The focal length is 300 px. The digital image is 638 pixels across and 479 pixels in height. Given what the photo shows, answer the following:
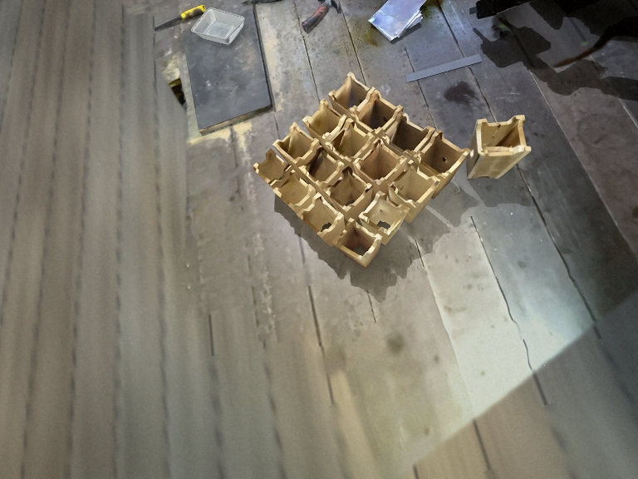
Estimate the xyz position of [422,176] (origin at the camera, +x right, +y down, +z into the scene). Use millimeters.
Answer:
(252, -153, 721)

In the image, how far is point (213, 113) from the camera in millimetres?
1073

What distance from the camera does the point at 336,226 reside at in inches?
29.37

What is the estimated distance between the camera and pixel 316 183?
76.1cm

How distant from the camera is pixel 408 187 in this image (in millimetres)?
809

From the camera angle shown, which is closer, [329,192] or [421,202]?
[421,202]

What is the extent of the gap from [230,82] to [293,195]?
57.5cm

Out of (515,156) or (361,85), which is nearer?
(515,156)

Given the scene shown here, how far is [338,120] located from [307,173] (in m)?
0.186

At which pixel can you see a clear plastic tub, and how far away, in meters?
(211,29), 1.197 meters

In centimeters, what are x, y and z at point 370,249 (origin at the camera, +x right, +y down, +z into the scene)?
(12.3, 2.5, 70.0)

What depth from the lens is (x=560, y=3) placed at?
918 mm

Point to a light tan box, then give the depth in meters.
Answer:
(488, 147), 0.784 meters

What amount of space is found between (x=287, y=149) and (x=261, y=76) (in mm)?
411

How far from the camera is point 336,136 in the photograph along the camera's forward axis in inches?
31.51

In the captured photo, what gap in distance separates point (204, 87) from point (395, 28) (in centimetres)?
71.7

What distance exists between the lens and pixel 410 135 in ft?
2.606

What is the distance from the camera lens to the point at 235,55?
1.130m

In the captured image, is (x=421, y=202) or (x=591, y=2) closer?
(x=421, y=202)

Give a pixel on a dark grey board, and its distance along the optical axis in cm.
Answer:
(232,86), 108.9 cm
